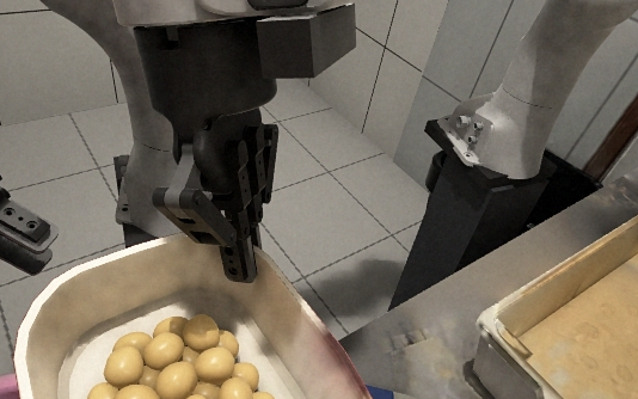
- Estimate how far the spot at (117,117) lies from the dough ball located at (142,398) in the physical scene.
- 2016 mm
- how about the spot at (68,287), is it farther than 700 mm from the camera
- No
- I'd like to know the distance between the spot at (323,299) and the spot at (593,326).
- 975 mm
